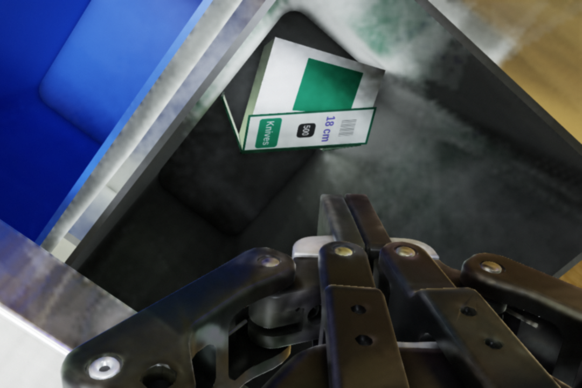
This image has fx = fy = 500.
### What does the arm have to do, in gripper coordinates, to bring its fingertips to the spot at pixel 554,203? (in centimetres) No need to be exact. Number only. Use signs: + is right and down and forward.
(16, 6, 15)

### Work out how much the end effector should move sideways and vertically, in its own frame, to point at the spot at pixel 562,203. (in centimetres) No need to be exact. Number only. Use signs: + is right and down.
(17, 5)

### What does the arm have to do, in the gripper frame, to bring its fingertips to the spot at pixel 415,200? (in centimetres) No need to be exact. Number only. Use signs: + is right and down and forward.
(12, 11, 28)

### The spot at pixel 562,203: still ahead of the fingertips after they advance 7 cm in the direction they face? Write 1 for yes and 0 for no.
1

